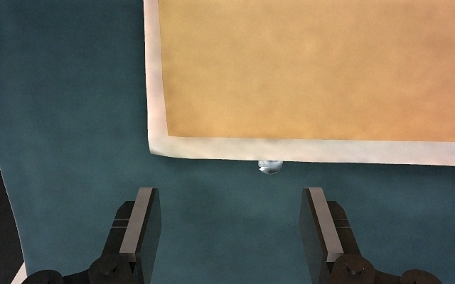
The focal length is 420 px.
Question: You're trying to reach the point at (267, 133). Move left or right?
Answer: Right.

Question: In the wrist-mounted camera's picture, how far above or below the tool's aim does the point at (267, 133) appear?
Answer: 26 millimetres up.

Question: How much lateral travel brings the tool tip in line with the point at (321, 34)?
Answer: 33 millimetres to the right.

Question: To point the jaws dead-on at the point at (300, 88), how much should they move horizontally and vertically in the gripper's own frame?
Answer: 27 millimetres to the right and 45 millimetres up.

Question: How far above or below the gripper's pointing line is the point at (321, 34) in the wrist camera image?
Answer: 65 millimetres up.

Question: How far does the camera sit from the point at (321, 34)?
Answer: About 151 millimetres.

